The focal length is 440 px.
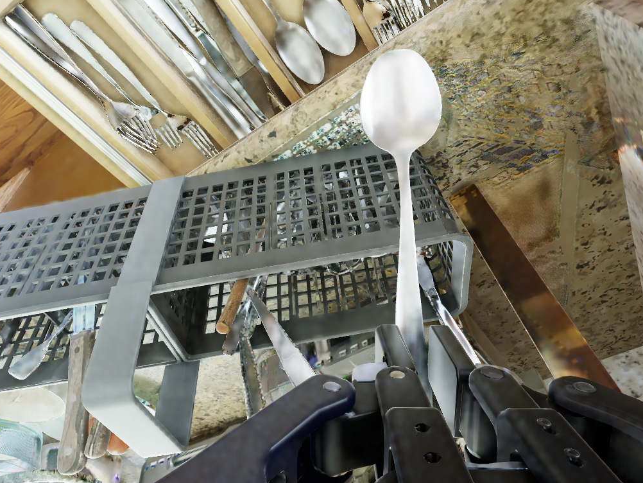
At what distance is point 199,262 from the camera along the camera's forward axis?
1.075ft

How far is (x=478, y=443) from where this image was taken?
11.9 centimetres

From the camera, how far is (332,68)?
1.549ft

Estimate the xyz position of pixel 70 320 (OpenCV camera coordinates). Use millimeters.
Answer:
(-231, 72, 406)

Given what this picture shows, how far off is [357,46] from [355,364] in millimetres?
355

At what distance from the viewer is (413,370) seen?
5.05 inches

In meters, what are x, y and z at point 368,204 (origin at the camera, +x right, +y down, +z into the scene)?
(0.049, -0.038, 0.455)

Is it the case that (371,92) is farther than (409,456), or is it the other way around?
(371,92)

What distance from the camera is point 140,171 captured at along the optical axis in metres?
0.507

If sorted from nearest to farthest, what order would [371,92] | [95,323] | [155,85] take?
[371,92]
[95,323]
[155,85]

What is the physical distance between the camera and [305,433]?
100 mm

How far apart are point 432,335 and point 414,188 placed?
20.9 cm

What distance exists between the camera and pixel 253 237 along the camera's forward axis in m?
0.338

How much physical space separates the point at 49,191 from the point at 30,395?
0.488m

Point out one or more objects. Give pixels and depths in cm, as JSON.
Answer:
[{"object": "long brown slab", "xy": [538, 325], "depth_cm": 32.6}, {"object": "dark grey cutlery basket", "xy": [154, 255], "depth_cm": 33.7}, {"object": "silver spoon", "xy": [389, 87], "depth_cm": 19.7}, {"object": "table knife", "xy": [162, 13], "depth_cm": 41.8}]

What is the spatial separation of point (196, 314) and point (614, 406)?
1.170 feet

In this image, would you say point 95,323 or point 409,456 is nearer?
point 409,456

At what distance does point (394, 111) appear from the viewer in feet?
0.641
